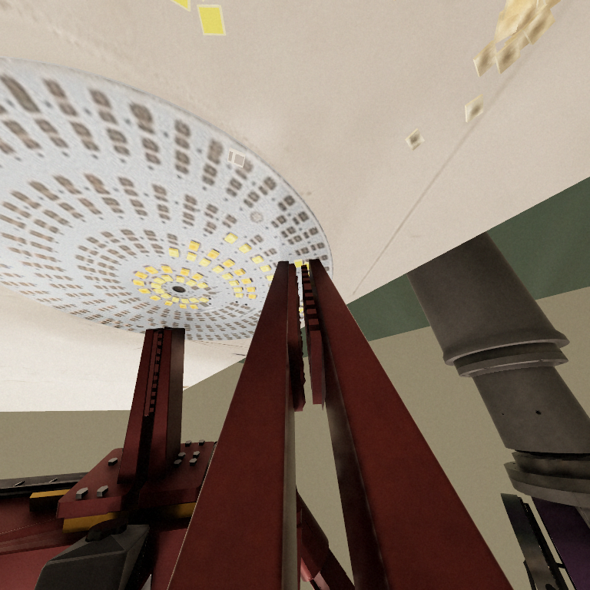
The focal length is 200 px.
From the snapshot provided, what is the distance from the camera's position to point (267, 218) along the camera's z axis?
0.063 metres

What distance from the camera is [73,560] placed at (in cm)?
6.7

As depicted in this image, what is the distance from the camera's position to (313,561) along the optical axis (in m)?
0.367

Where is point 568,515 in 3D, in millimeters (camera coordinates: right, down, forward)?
(325, 263, 241)

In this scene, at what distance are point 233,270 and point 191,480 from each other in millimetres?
109

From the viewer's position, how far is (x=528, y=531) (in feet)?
0.798

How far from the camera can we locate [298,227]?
0.217 ft

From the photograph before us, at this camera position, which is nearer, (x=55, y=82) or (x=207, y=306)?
(x=55, y=82)

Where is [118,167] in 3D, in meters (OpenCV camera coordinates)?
(-0.042, -0.030, 0.049)

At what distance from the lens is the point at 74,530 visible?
89 millimetres

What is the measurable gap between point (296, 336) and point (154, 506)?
128 mm

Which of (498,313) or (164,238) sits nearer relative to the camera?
(164,238)

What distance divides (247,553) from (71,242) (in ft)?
0.311

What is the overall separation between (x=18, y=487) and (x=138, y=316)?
104 mm

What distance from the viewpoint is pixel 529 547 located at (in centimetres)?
23.5

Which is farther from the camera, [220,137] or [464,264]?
[464,264]

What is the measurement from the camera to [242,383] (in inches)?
1.12
